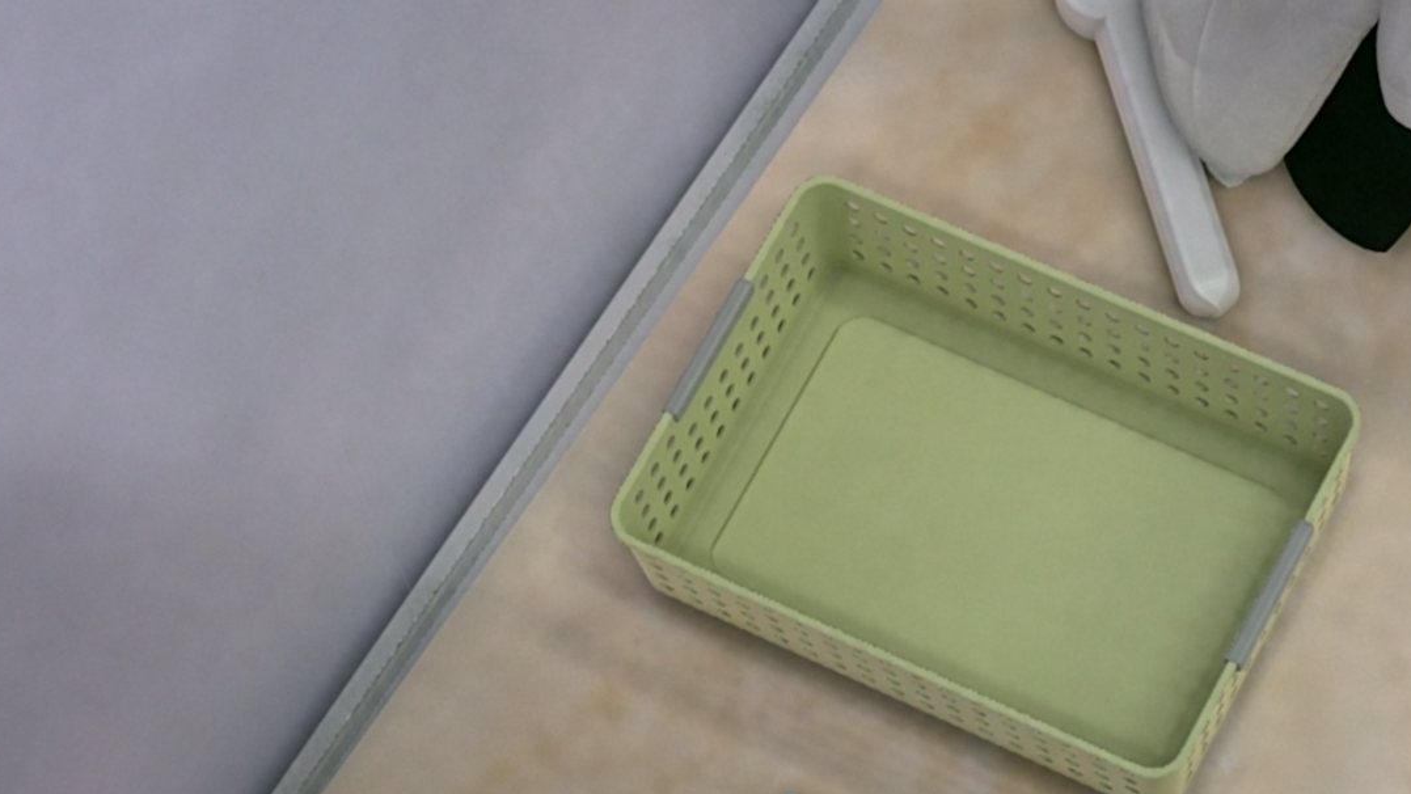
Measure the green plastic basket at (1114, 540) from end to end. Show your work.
Physical span ≈ 30.8 cm
Edges: (694, 351), (1277, 616)
Apparent span = √((1277 - 694)² + (616 - 351)²) = 640 px
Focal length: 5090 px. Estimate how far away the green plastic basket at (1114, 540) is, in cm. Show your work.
Depth = focal length · physical span / apparent span = 5090 · 30.8 / 640 = 245.0 cm
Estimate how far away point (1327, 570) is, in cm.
241.8
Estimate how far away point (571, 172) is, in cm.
245.0
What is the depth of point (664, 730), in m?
2.42
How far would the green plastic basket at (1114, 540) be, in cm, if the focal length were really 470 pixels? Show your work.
Depth = focal length · physical span / apparent span = 470 · 30.8 / 640 = 22.6 cm
